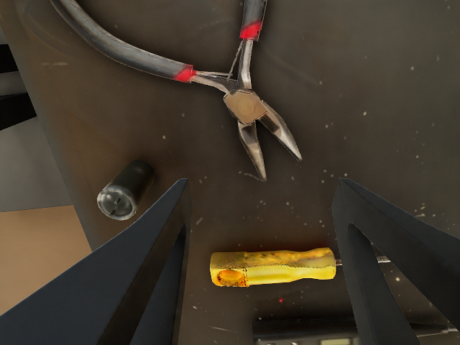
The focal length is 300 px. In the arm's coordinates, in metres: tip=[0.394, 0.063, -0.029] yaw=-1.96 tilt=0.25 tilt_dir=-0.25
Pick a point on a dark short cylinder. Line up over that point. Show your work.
Dark short cylinder: at (119, 205)
Spot straight below the gripper: (257, 155)
Offset right in the image ≈ -0.055 m
Offset up in the image ≈ -0.012 m
Image right, in the arm's axes = (cos(yaw), sin(yaw)) = (cos(-1.96), sin(-1.96)) = (-0.379, -0.925)
Image up, in the arm's axes = (-sin(yaw), cos(yaw)) = (0.925, -0.379)
Move = offset right × image right + offset up × image up = -0.055 × (-0.379, -0.925) + (-0.012) × (0.925, -0.379) = (0.010, 0.055) m
Goal = tip + move = (0.394, 0.063) + (0.010, 0.055) = (0.404, 0.118) m
Length of the move = √(0.010² + 0.055²) = 0.056 m
Already lined up (within 0.02 m)? 0.056 ≥ 0.02, so no
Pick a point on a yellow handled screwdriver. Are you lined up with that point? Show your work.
Yellow handled screwdriver: at (256, 272)
Spot straight below the gripper: (257, 155)
Offset right in the image ≈ 0.002 m
Offset up in the image ≈ -0.060 m
Image right, in the arm's axes = (cos(yaw), sin(yaw)) = (cos(-1.96), sin(-1.96)) = (-0.379, -0.925)
Image up, in the arm's axes = (-sin(yaw), cos(yaw)) = (0.925, -0.379)
Move = offset right × image right + offset up × image up = 0.002 × (-0.379, -0.925) + (-0.060) × (0.925, -0.379) = (-0.056, 0.021) m
Goal = tip + move = (0.394, 0.063) + (-0.056, 0.021) = (0.338, 0.084) m
Length of the move = √((-0.056)² + 0.021²) = 0.060 m
Lined up (within 0.02 m)? 0.060 ≥ 0.02, so no
